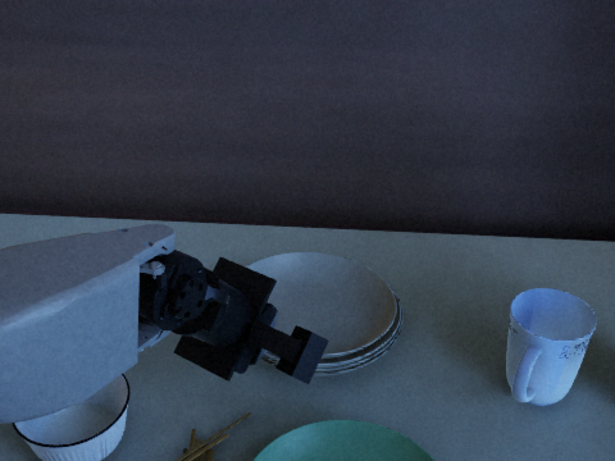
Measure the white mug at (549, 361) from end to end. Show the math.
Physical size: about 11.9 cm
Edge pixels: (546, 405), (555, 289)
Apparent size = sqrt((555 - 546)^2 + (405 - 289)^2) = 116 px
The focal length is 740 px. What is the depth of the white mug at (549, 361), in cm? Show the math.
Depth = focal length * physical size / apparent size = 740 * 11.9 / 116 = 75.9 cm
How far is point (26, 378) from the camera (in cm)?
47.3
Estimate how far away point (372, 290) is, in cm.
87.7
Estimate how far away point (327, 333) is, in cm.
82.4
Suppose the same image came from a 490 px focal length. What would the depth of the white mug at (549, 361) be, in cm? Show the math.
Depth = focal length * physical size / apparent size = 490 * 11.9 / 116 = 50.3 cm
